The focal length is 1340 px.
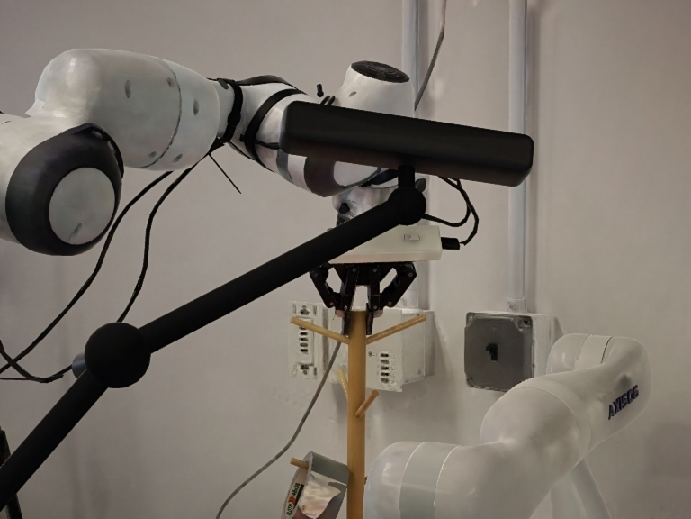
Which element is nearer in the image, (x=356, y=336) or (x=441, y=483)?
(x=441, y=483)

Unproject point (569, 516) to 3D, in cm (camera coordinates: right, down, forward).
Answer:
(23.7, 27.1, 141.4)

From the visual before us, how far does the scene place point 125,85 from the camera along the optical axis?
1229 mm

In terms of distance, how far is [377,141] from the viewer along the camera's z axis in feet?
2.962

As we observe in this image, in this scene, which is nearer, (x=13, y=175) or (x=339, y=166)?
(x=13, y=175)

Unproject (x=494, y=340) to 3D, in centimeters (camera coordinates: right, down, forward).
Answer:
(19.7, 10.7, 177.7)

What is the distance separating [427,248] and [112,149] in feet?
1.442

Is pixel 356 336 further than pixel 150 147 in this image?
Yes

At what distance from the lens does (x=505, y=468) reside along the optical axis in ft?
3.487

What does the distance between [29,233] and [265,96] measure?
0.438 m

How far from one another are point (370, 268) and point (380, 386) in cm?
30.2

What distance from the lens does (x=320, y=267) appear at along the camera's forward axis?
1.637 metres

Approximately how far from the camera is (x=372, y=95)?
1485 mm

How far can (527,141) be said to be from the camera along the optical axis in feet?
3.012

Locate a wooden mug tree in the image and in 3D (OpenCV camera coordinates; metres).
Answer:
[358,405], at (0.016, 0.184, 1.690)

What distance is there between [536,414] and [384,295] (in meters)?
0.509

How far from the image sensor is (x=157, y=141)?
4.146 ft

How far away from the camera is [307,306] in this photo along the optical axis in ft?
6.438
